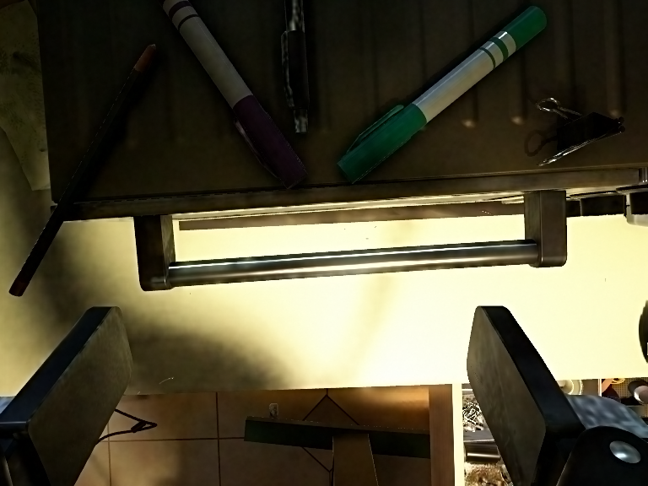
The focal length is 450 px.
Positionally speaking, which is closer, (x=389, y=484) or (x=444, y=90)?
(x=444, y=90)

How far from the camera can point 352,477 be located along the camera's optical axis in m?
1.093

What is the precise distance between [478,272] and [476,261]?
0.256m

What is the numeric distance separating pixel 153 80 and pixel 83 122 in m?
0.047

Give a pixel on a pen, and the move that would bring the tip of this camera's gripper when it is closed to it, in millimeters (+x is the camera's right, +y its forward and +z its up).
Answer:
[291,58], offset (-12, 128, 120)

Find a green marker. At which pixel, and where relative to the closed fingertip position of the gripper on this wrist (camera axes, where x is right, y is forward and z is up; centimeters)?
(375, 144), offset (3.4, 12.5, 7.2)

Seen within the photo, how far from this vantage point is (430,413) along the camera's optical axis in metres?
0.733

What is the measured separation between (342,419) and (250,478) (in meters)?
0.359

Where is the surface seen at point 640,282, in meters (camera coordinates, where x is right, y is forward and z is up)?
(0.360, 0.515, -0.045)

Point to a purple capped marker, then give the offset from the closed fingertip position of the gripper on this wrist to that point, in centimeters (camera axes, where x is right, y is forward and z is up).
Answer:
(264, 129), offset (-2.7, 12.5, 8.0)

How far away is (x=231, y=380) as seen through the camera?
1.720 feet

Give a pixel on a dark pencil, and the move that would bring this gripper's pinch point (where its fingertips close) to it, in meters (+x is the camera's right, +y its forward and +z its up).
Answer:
[141,71], offset (-0.098, 0.132, 0.115)

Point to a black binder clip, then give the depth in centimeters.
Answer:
(593, 132), 22.9 centimeters

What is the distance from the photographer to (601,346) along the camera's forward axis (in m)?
0.518

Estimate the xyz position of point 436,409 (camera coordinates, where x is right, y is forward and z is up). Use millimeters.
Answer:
(171, 688, -253)

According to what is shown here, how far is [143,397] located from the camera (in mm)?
1469

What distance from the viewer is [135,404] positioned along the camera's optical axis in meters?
1.470

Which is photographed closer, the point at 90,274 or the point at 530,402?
the point at 530,402

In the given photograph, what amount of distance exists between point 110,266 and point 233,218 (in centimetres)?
15.2

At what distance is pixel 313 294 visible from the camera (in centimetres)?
52.0

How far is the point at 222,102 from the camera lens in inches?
10.29

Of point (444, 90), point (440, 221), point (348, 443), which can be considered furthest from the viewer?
point (348, 443)
